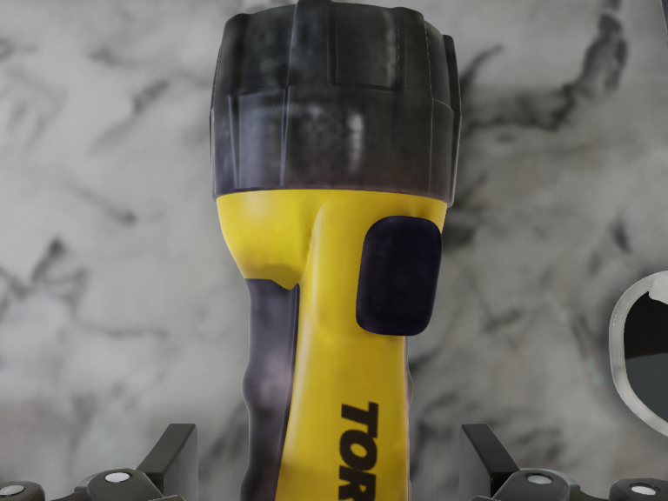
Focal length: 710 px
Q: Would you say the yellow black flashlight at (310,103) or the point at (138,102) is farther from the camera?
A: The point at (138,102)
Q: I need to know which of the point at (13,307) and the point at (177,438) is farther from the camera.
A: The point at (13,307)
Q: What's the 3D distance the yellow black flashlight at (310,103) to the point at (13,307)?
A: Roughly 0.129 m
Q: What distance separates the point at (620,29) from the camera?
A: Roughly 0.223 m
